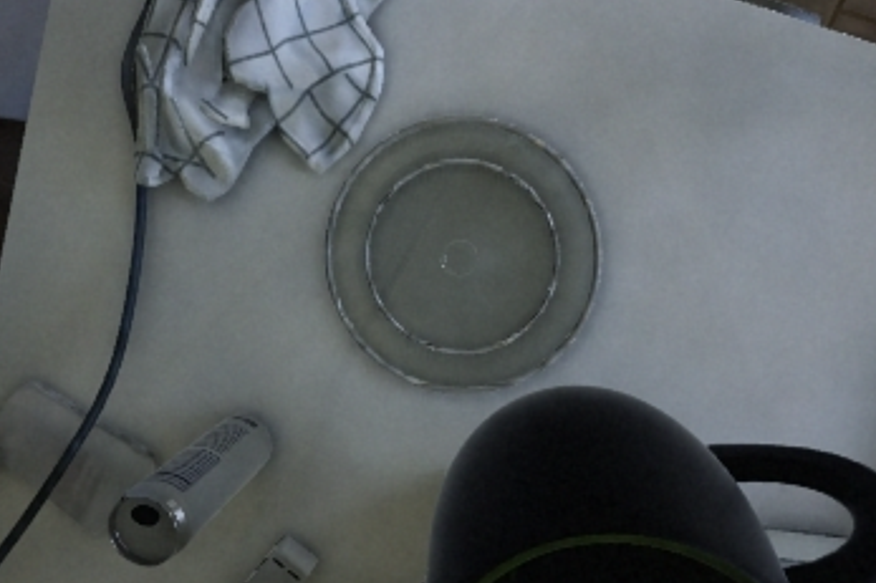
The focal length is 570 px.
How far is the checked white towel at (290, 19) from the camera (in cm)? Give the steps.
Actual size ~ 17.3 cm
Edge pixels: (151, 0), (371, 30)
Size in pixels = sqrt((371 - 151)**2 + (30 - 0)**2) = 222 px
Depth = focal length * actual size / size in pixels = 570 * 17.3 / 222 = 44.4 cm
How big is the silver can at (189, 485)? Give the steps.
Actual size ~ 15.4 cm
Edge pixels: (121, 554), (257, 419)
Size in pixels = sqrt((257 - 121)**2 + (554 - 419)**2) = 192 px
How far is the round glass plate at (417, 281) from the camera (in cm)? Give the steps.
Actual size ~ 23.2 cm
Edge pixels: (463, 116), (463, 393)
Size in pixels = 393 - 116 = 277 px
Depth = focal length * actual size / size in pixels = 570 * 23.2 / 277 = 47.7 cm
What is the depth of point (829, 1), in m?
1.07
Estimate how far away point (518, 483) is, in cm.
14.9
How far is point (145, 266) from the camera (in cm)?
53.8
